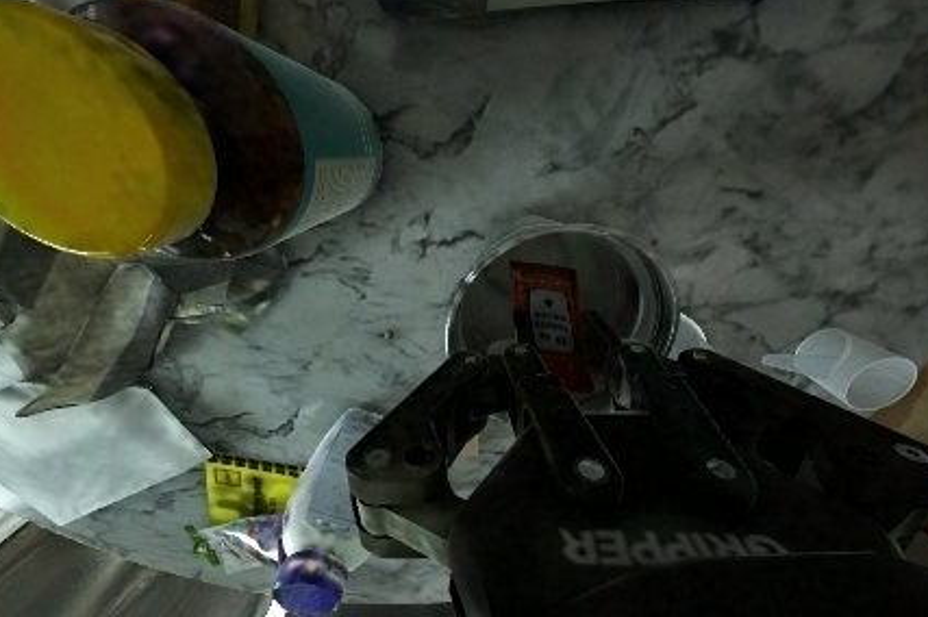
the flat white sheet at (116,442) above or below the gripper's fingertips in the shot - Below
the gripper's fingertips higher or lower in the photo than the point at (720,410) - Higher
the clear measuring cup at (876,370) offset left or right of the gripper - 0.276 meters to the right
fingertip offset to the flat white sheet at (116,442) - 0.365 meters to the left; 0.159 meters down; 0.082 meters forward
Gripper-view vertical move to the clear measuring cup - Down
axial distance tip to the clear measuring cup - 0.083 meters
